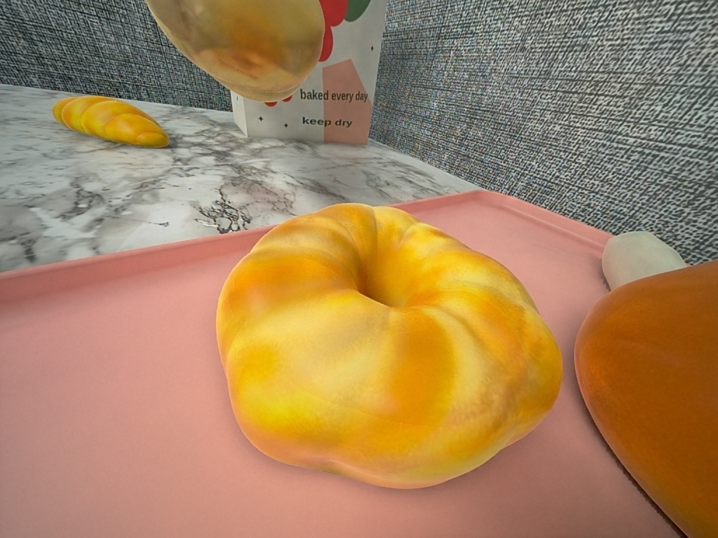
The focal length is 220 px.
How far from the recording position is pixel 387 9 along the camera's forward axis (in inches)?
18.19

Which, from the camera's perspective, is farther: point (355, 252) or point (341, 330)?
point (355, 252)

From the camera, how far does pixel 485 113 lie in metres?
0.342

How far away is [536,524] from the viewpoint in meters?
0.052

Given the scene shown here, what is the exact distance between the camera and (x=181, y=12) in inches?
3.33

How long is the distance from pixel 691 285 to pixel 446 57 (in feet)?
1.598

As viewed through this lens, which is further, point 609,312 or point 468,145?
point 468,145

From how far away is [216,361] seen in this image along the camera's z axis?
2.71 inches

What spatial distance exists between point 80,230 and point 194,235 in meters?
0.049

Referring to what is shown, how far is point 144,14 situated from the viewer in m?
0.409

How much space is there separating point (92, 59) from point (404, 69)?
58.4 cm

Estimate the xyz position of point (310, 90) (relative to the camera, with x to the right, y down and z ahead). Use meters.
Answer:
(-0.069, -0.256, 0.320)

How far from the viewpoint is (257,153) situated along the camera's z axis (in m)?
0.267

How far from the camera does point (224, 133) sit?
12.66 inches

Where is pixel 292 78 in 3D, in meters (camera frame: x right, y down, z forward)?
(-0.034, -0.097, 0.114)

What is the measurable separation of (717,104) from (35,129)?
23.92 inches

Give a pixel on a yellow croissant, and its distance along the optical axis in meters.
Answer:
(124, 129), 0.209 meters

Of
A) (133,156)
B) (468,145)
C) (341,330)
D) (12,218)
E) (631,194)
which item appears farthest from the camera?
(468,145)

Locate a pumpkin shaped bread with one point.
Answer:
[350, 380]
